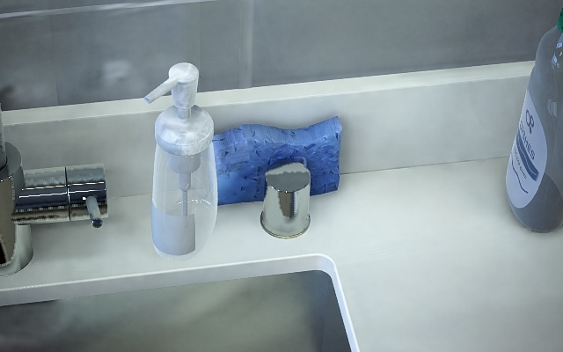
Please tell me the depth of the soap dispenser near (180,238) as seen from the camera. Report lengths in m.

1.20 m

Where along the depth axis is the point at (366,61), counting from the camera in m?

1.23 m

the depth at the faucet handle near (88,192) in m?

1.16 m

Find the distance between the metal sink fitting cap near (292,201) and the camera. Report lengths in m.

1.22 m

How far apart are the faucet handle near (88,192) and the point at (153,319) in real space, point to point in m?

0.15 m

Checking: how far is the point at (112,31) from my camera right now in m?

1.16 m

